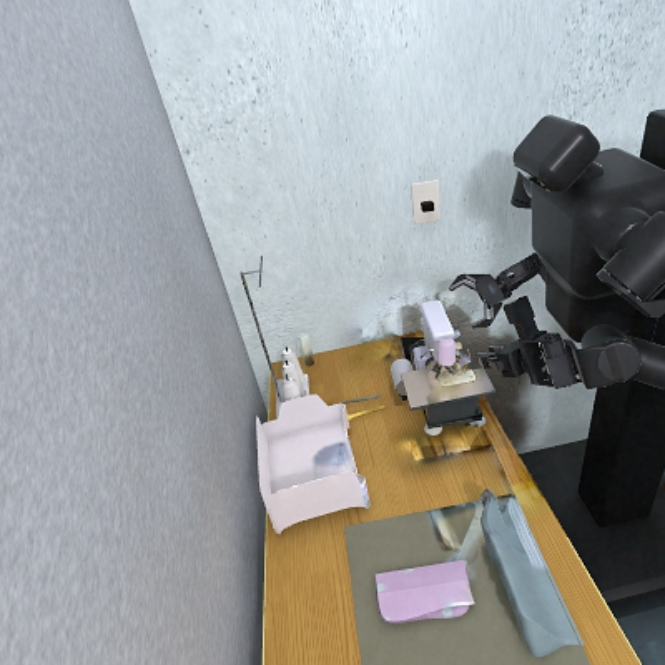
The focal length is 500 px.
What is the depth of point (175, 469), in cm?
73.3
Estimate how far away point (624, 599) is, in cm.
138.8
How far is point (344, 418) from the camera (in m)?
1.164
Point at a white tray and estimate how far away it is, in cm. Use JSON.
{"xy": [288, 464], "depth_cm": 109.6}
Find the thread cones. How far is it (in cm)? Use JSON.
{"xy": [291, 391], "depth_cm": 118.9}
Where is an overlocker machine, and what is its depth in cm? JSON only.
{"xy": [446, 383], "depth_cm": 115.1}
